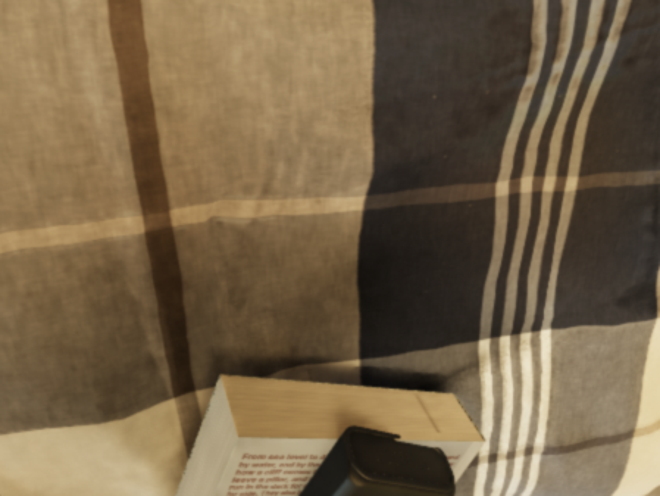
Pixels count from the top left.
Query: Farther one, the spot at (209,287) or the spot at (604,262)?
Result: the spot at (604,262)
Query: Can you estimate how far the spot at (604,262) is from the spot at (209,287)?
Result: 18.9 cm
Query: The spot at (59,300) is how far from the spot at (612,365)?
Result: 25.8 cm
